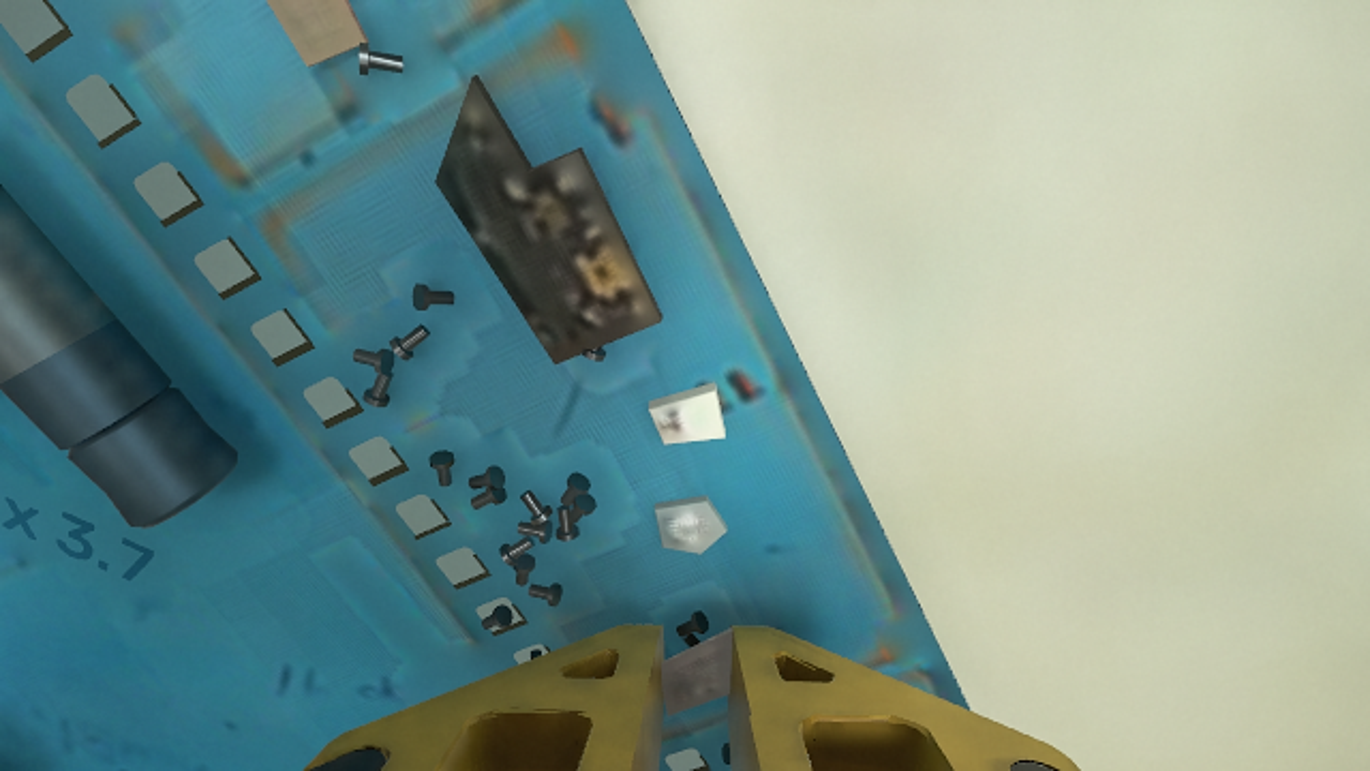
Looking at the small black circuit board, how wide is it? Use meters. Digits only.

0.014

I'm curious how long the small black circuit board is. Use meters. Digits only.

0.027

